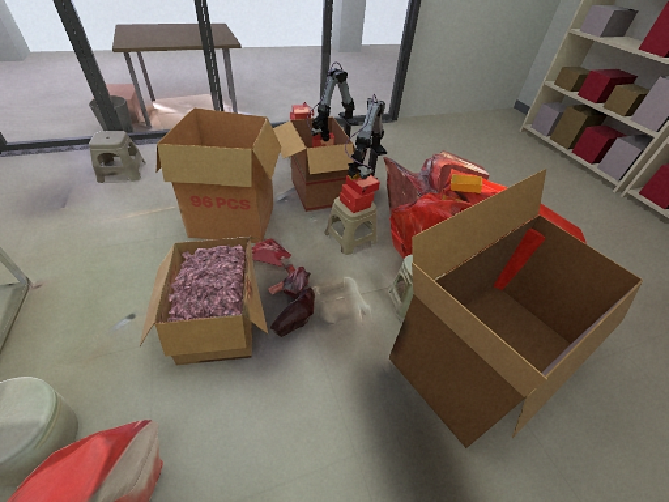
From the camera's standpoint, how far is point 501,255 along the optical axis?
5.850ft

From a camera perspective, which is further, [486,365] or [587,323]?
[587,323]

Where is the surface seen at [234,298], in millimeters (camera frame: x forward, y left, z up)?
(1504, 448, -214)

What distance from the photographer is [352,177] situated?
1.98 meters

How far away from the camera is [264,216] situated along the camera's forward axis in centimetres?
227.6

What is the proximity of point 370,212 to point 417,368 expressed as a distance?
998mm

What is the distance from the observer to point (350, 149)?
2.28 m

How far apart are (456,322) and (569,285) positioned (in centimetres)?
100.8

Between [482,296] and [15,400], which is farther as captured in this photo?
[482,296]

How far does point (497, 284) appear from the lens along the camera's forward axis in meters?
2.10

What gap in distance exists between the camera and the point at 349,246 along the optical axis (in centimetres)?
221.6

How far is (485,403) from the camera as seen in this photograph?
1242mm

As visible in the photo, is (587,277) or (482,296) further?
(482,296)

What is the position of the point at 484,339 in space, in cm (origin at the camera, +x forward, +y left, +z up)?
(104.3, -46.5, -27.4)

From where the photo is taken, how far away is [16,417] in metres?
1.20

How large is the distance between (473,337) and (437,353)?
11.84 inches

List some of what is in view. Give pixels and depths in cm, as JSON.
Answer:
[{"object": "red gift box", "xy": [370, 187], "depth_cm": 204.8}, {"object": "plastic stool", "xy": [110, 141], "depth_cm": 251.8}, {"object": "large carton", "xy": [463, 352], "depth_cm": 123.9}]

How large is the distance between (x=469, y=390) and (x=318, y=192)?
1.65 meters
